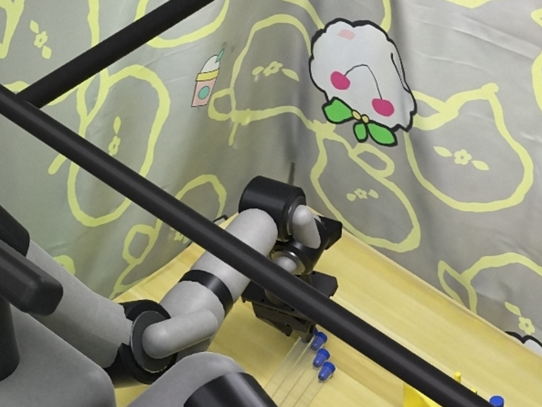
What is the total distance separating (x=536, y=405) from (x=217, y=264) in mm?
467

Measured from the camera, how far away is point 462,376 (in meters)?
2.504

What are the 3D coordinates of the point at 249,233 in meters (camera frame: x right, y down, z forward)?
(-0.023, 0.033, 2.284)

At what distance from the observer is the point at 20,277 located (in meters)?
1.707

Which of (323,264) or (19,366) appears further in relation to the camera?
(323,264)

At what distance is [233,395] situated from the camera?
175.6cm

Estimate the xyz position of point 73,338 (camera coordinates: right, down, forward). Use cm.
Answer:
(-19.6, 13.4, 207.0)

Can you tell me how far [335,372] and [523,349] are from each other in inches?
9.07

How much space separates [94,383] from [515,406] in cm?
78.8

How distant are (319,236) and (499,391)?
30.9cm

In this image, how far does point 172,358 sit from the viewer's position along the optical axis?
2.155 metres

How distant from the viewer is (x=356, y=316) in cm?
144.6

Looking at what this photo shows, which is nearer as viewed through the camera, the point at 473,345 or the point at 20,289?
the point at 20,289

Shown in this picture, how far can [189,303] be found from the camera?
219.5 centimetres

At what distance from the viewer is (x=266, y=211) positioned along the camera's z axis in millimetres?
2321

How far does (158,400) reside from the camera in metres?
1.773

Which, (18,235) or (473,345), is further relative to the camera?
(473,345)
